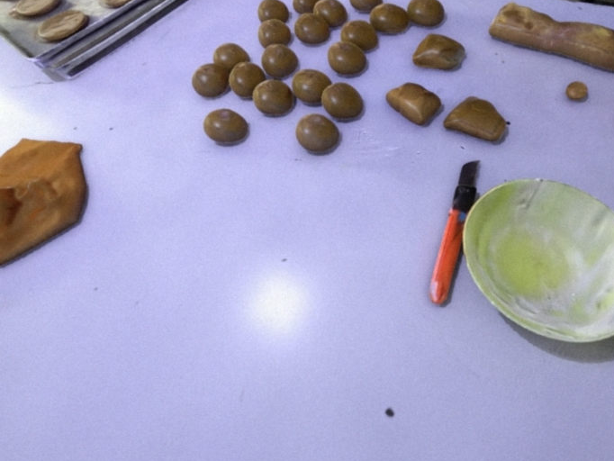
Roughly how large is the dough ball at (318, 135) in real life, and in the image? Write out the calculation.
True size ~ 6.1 cm
Edge pixels: (301, 118), (331, 148)
Size in the image = sqrt((331 - 301)**2 + (148 - 118)**2) = 42 px
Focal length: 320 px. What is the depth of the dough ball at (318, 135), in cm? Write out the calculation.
Depth = focal length * true size / size in the image = 320 * 6.1 / 42 = 46.5 cm
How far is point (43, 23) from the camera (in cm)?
66.1
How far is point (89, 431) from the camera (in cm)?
33.1
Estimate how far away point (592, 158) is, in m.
0.412
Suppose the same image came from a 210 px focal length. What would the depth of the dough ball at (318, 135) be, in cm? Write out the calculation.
Depth = focal length * true size / size in the image = 210 * 6.1 / 42 = 30.5 cm
